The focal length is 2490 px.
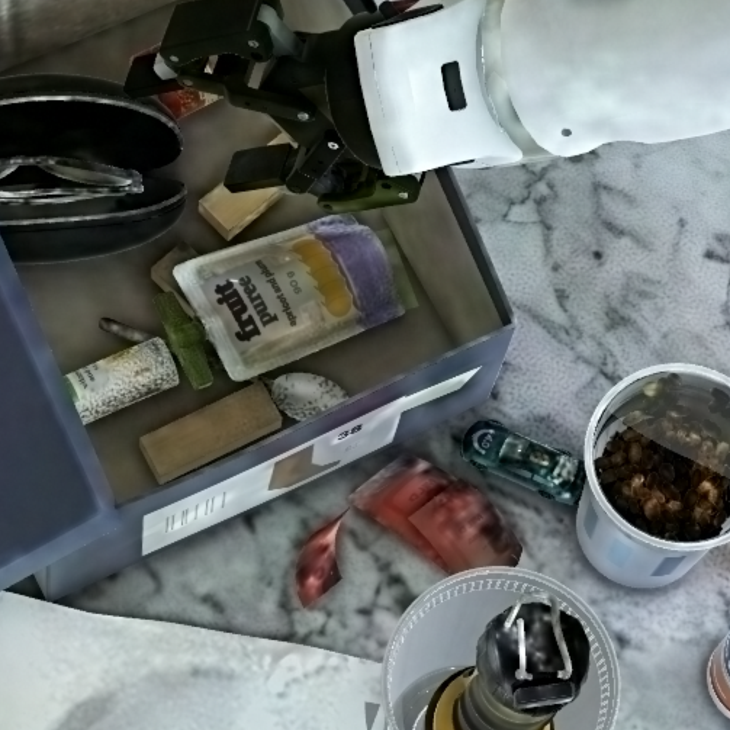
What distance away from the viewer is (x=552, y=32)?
41.30 inches

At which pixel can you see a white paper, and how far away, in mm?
[219, 726], 1309 mm

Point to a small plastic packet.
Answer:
(309,290)

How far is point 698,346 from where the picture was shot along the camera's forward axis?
1.416 metres

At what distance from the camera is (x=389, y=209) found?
1.414 m

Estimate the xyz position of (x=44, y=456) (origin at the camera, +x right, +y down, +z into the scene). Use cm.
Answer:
(-15.8, 4.5, 122.2)

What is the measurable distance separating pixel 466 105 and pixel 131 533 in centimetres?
33.9

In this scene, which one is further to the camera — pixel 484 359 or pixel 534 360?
pixel 534 360

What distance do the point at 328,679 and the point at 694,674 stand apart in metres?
0.198

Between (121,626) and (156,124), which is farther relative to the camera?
(156,124)

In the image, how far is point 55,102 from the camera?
1398mm

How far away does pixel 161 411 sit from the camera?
1.373 meters

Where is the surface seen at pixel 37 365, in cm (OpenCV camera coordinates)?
(-16.3, 0.0, 123.3)

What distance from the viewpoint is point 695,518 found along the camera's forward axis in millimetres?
1288

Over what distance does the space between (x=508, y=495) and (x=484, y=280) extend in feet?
0.441

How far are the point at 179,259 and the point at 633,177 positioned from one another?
0.892 feet

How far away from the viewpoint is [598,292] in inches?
56.05

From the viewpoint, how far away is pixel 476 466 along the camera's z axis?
54.20 inches
